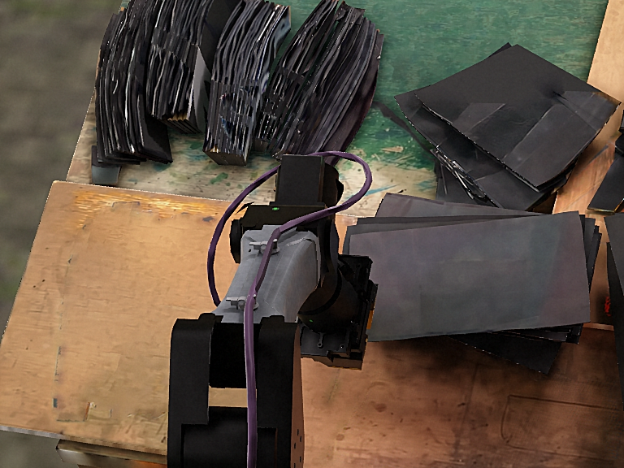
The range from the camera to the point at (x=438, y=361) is 1.68 meters.
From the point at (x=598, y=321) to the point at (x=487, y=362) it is 0.12 meters.
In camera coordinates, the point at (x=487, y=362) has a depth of 1.67 meters.
